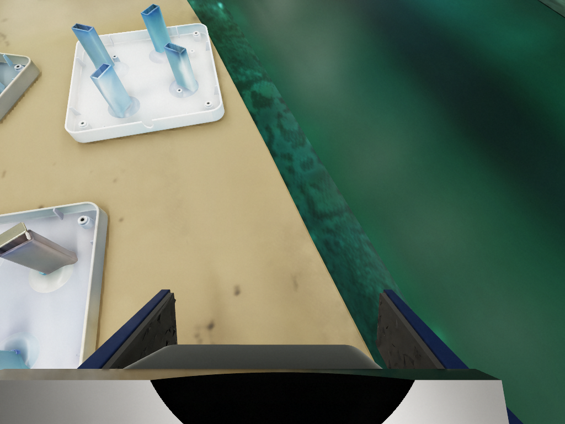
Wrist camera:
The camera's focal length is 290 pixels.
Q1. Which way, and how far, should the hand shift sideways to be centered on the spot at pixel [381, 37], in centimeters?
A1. Right 12.7 centimeters

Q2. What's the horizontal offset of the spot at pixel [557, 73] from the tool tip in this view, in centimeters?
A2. Right 32.3 centimeters

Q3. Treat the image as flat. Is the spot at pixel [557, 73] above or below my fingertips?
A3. Above

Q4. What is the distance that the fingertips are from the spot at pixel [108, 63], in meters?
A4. 0.321 meters

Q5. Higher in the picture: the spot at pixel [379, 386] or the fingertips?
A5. The fingertips

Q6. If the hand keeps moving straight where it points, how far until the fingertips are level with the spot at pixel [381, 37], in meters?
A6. 0.278 meters

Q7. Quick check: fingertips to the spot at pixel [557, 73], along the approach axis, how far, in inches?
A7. 9.5 inches

